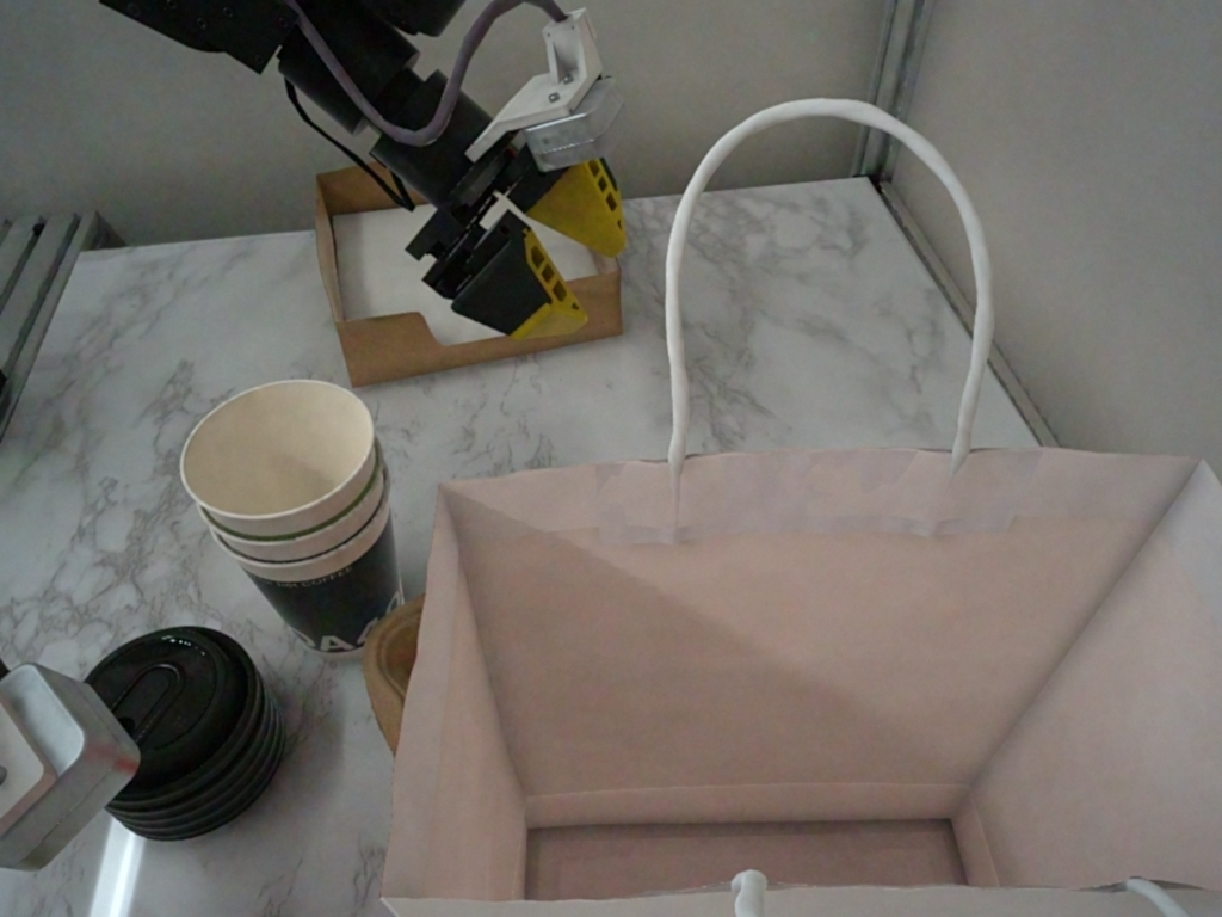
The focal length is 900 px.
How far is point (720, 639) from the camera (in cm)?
32.0
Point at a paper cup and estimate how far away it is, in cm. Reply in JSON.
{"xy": [241, 468], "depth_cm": 45.8}
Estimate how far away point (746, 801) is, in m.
0.427
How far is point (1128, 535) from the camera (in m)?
0.272
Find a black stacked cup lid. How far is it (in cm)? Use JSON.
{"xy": [177, 836], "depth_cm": 43.8}
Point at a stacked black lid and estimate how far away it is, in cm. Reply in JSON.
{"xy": [165, 829], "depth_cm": 43.0}
